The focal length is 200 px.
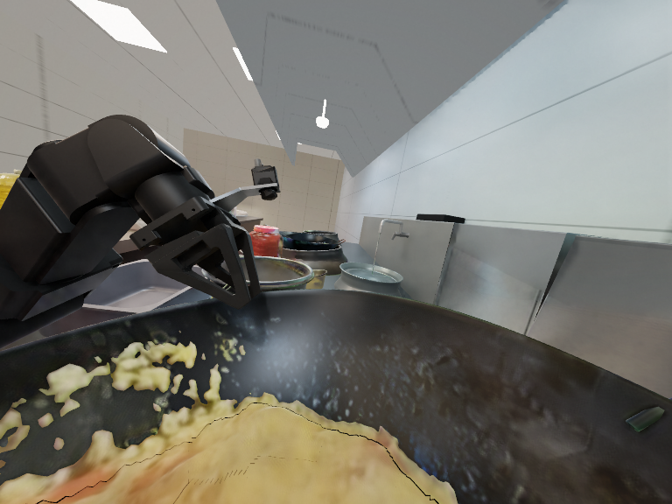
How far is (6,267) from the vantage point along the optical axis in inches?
8.64

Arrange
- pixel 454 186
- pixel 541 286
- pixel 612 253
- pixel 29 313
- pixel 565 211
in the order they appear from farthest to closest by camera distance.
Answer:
pixel 454 186 → pixel 565 211 → pixel 541 286 → pixel 612 253 → pixel 29 313

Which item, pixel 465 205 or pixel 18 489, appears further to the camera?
pixel 465 205

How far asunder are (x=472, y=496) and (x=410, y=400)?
8.7 centimetres

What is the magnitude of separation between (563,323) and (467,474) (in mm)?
485

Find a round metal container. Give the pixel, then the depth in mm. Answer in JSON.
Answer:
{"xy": [388, 275], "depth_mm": 1220}

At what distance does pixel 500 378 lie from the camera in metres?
0.230

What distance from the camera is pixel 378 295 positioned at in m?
0.342

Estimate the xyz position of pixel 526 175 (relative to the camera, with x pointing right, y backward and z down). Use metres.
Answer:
(0.699, -0.751, -0.281)

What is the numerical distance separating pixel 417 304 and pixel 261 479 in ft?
0.868

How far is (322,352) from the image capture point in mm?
317

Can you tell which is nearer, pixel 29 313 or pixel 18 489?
pixel 18 489

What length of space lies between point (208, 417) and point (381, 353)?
23.3 cm

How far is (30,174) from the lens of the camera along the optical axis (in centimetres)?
19.1

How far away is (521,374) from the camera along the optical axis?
0.220 metres

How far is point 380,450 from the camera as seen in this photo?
0.735ft

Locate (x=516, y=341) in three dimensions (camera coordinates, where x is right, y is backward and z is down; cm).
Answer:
(20.6, -23.4, 10.2)

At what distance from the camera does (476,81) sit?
3.543 feet
